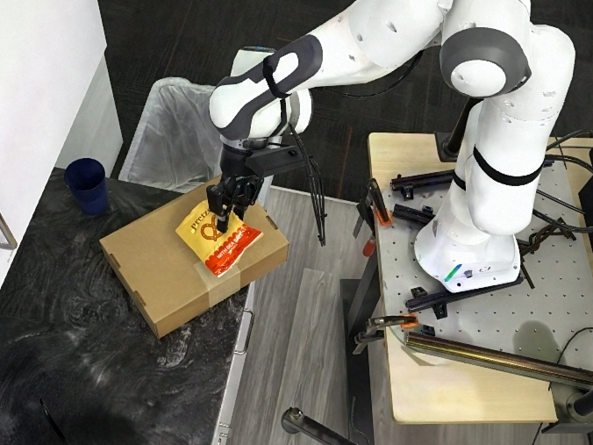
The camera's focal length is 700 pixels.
Q1. delta depth the bin at (142, 128) vs the dark blue cup at (92, 180)? (in cm) Round it. Say it as you would aloud.
A1. Thirty-two centimetres.

Q2. Give the depth of the spot at (460, 382) relative to the camera. (in cm) Round it. Say it as you would aloud.
A2. One hundred forty centimetres.

Q3. Are the camera and the yellow wrapper at (200, 235) more than 60 centimetres apart? Write 1 for yes and 0 for no.
A3. 1

Q4. Please report the distance between the lens and the spot at (263, 290). (in cm) Round it. Say it as you would aloud.
A4. Two hundred forty-one centimetres.

Q5. In this image, which is closer: the spot at (246, 395) or the spot at (398, 14)?
A5. The spot at (398, 14).

Q6. Work out how far the spot at (125, 318) is from the camera's viewpoint. (in cm) Round it. Say it as you would aloud.
A6. One hundred forty-two centimetres.

Q7. How much distance separates the camera from the spot at (199, 7)? (in cm) Round it. Say it as you would aloud.
A7. Three hundred two centimetres.

Q8. How far off is the spot at (256, 434) from whoever took this picture? (in cm) Round it. Say it as you would aloud.
A8. Two hundred seventeen centimetres.

